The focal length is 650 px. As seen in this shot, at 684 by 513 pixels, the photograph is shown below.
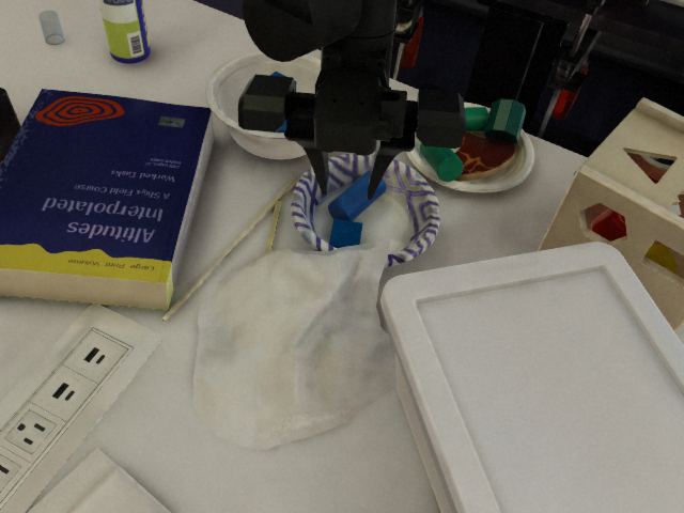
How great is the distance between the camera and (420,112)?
52.6cm

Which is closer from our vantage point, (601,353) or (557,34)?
(601,353)

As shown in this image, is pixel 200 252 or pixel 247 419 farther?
pixel 200 252

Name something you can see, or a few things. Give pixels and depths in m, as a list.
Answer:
- plate [496,182]: 0.718 m
- crumpled paper towel [281,357]: 0.548 m
- green cylinder [450,170]: 0.695 m
- blue spray bottle [129,42]: 0.790 m
- lidded plastic storage bin [430,461]: 0.486 m
- blue book [72,182]: 0.621 m

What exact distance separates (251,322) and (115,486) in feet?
0.551

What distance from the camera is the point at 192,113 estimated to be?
2.296 feet

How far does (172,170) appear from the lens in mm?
644

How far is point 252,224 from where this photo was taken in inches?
25.98

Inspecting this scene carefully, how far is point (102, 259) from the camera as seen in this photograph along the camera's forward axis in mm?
567

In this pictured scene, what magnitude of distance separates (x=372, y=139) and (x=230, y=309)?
0.213m

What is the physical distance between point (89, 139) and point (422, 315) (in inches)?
15.82

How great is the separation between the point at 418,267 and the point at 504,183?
150 mm

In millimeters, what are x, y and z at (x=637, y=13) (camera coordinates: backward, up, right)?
(-706, 263, 320)

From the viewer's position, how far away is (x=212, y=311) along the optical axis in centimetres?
59.4

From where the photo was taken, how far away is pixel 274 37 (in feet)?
1.429

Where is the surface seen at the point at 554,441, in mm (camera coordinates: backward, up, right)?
(-414, -118, 135)

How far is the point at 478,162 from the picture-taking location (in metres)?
0.730

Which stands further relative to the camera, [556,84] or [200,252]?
[556,84]
